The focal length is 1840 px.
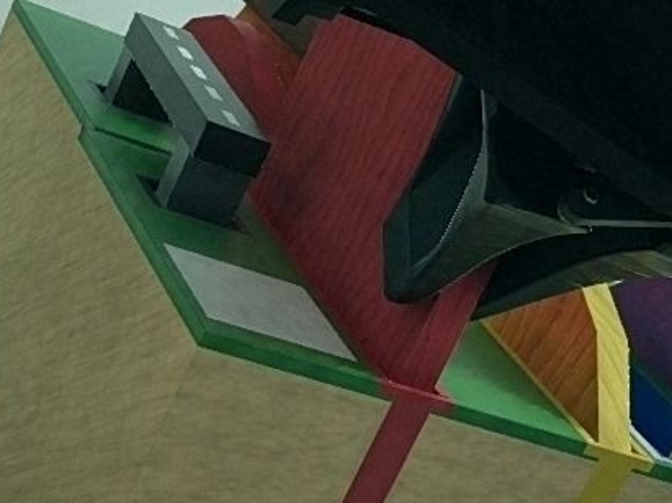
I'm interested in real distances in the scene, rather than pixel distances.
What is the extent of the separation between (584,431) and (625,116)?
0.403 feet

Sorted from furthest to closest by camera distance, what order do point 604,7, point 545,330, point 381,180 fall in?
point 545,330, point 381,180, point 604,7

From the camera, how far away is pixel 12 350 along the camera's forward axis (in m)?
0.492

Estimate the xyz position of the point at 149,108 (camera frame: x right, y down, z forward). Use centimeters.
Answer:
(-5.4, -4.1, 53.5)

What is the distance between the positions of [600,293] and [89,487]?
5.48 inches

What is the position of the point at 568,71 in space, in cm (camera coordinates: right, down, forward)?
(4.2, -3.3, 33.5)

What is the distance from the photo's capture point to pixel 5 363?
493mm

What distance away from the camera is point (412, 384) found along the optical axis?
0.412 meters

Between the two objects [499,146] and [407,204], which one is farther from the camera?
[407,204]

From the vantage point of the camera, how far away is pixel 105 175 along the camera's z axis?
1.528ft

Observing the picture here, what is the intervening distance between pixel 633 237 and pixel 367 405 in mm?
75

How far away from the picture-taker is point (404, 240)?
40.7 cm

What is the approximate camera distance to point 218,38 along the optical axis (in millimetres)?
572

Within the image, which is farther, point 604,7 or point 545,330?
point 545,330

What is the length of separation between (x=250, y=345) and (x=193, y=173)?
0.081m

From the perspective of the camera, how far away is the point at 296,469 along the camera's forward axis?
0.407 metres

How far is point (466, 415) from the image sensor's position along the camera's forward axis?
16.38 inches
